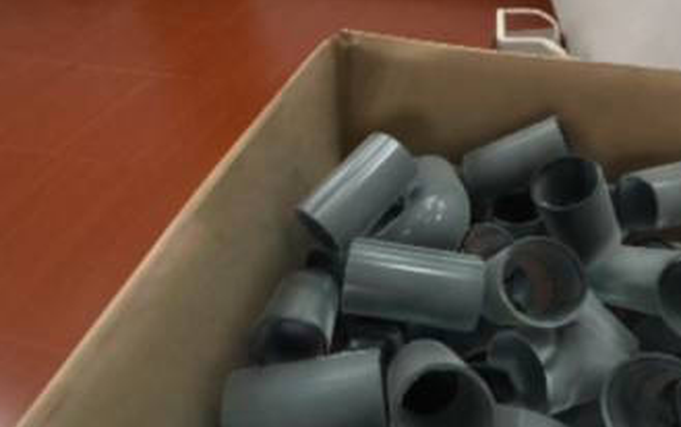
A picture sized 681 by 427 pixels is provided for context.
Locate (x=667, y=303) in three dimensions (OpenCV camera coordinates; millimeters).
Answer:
(119, 33, 146)

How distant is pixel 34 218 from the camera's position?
126.5 cm

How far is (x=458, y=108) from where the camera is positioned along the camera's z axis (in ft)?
0.705

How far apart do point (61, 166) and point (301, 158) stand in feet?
4.960

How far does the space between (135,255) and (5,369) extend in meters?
0.328

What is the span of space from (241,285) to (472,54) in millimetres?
147

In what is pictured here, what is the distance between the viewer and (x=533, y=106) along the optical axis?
0.204 metres

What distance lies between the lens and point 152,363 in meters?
0.109

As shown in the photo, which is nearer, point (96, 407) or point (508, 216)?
point (96, 407)

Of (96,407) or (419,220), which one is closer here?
(96,407)

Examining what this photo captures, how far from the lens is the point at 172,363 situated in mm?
119

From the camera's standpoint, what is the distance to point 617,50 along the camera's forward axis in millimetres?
1233

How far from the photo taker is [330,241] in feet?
0.612

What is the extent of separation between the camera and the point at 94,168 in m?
1.418

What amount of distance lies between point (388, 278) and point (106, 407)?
8.5 cm

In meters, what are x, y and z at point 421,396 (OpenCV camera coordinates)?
(0.031, 0.068, 0.160)

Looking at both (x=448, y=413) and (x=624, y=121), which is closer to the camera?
(x=448, y=413)
